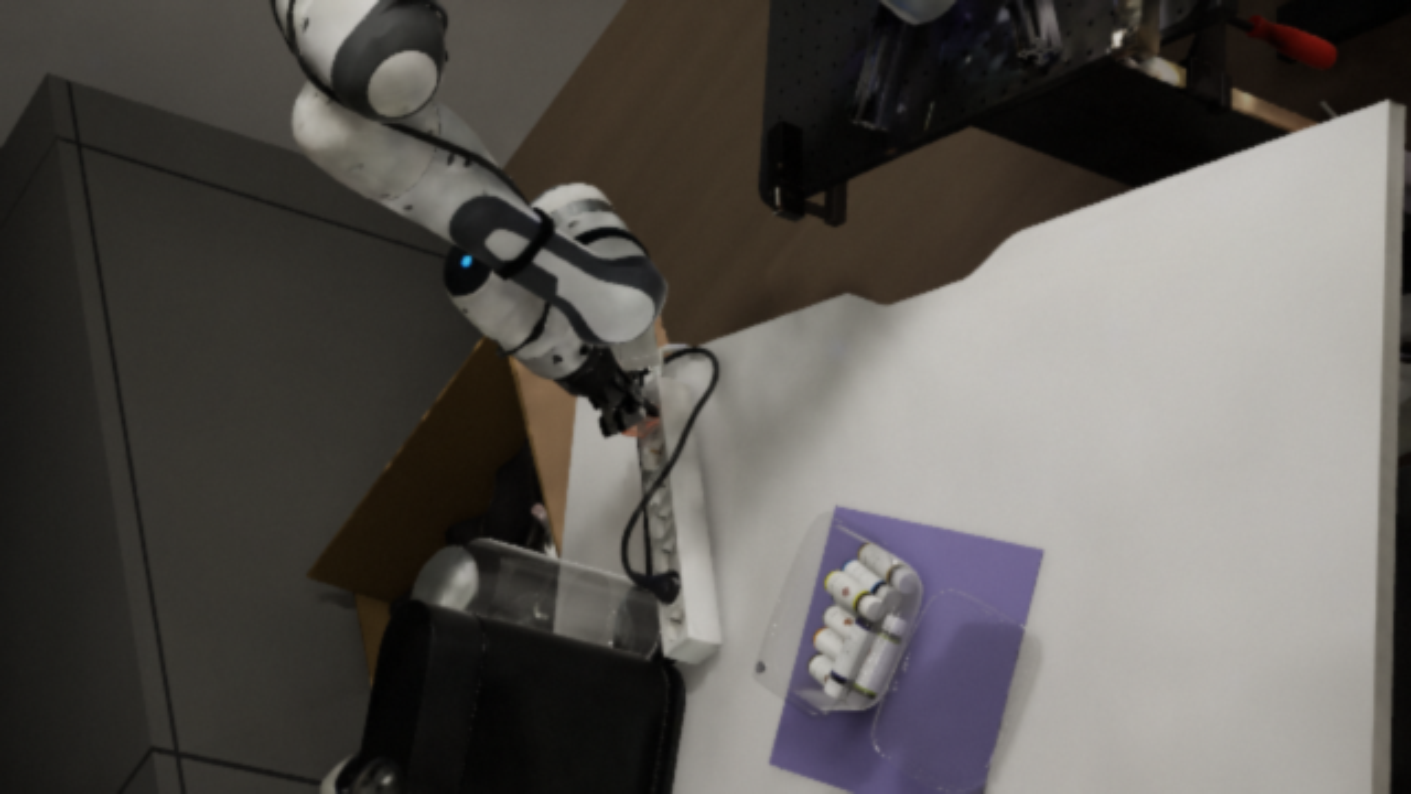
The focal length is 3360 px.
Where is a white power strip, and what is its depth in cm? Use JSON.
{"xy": [680, 519], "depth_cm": 345.2}
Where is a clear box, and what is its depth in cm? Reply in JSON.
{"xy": [955, 658], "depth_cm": 304.0}
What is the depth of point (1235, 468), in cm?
284.2
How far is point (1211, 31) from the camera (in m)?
3.081
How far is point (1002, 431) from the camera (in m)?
3.113
